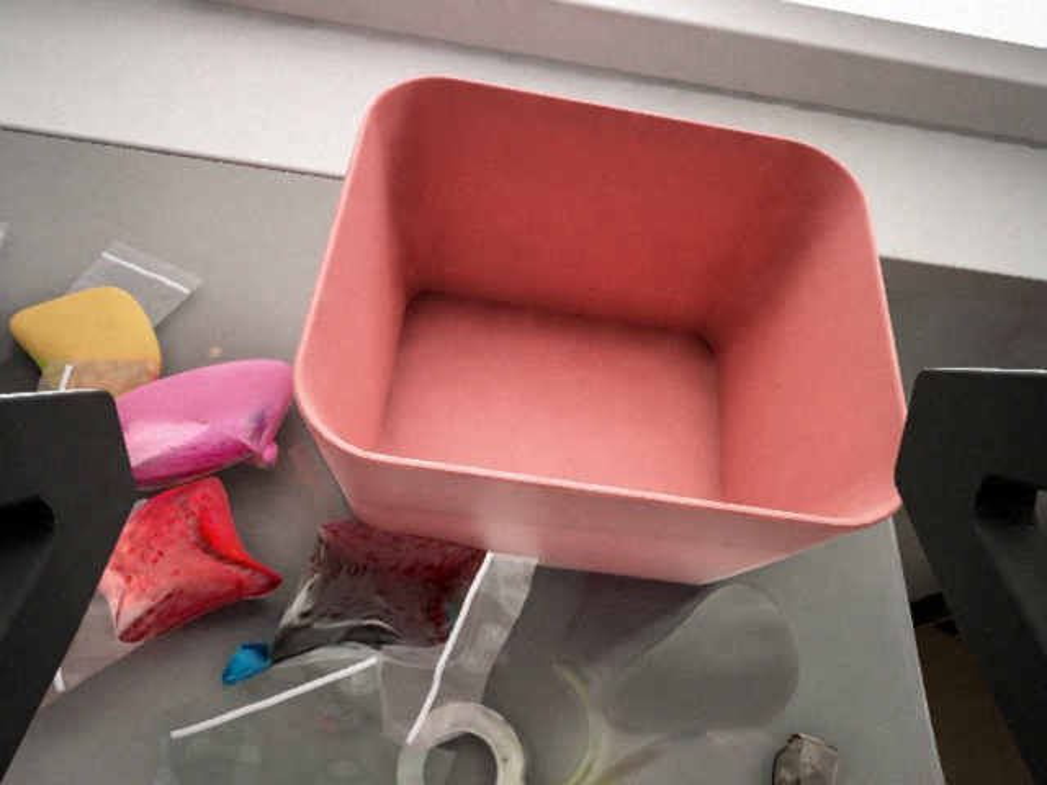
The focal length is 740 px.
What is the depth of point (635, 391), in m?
0.326
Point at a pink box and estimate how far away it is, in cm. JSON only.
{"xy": [745, 311], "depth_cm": 31.6}
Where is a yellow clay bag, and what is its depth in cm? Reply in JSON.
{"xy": [90, 321], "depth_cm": 29.8}
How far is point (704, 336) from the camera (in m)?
0.342
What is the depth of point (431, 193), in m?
0.287
